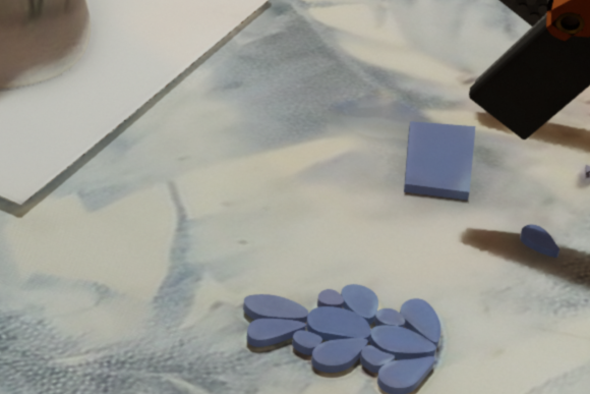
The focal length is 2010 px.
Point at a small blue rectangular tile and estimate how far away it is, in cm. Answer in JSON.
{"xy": [441, 159], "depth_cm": 60.8}
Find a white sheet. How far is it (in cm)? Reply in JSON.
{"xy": [131, 23], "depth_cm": 65.1}
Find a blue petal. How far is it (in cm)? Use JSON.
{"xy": [427, 317], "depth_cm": 54.5}
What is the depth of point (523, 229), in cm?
58.4
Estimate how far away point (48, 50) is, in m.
0.617
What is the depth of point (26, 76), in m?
0.613
